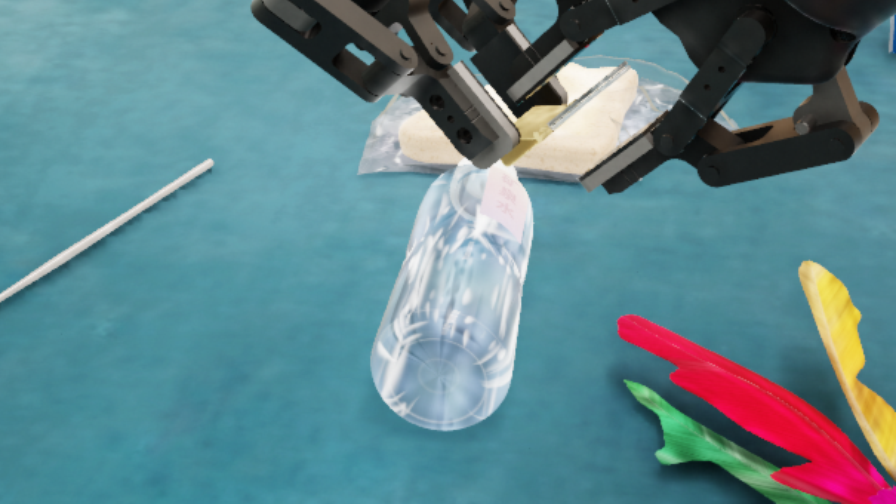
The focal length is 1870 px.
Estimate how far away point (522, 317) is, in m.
0.836
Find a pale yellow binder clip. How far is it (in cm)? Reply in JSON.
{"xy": [553, 117], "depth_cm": 70.6}
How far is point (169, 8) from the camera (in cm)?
118.9
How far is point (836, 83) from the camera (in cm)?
62.1
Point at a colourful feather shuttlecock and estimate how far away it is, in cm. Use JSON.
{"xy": [785, 423], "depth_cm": 71.7}
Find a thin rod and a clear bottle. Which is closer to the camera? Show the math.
Thin rod: pixel (37, 274), depth ≈ 88.6 cm
Clear bottle: pixel (468, 362), depth ≈ 73.7 cm
Comparison: 73.7 < 88.6
Answer: clear bottle
